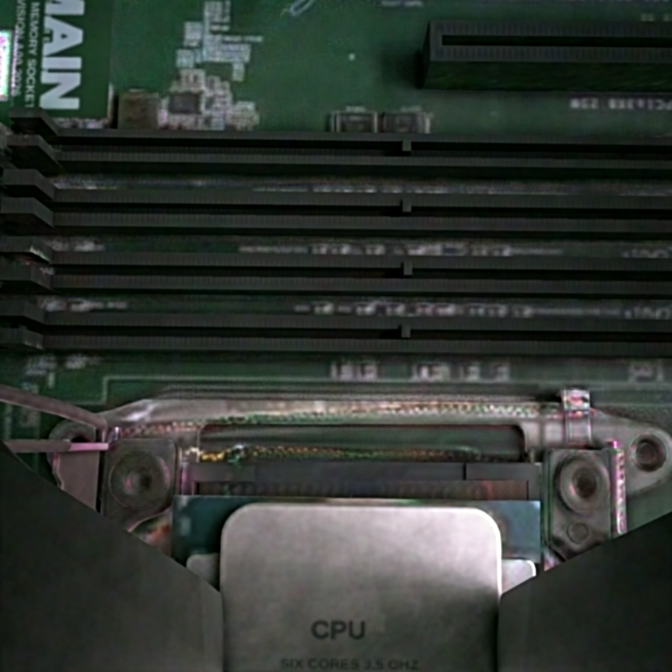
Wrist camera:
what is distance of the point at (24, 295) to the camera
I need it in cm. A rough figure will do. 13 cm or so.
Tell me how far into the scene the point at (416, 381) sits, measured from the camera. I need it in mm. Approximately 133 mm.
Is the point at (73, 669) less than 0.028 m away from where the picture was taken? no
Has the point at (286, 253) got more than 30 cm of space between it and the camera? no
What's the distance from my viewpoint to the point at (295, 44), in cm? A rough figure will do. Around 14 cm.
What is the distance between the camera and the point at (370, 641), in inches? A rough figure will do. Roughly 4 in from the viewpoint.
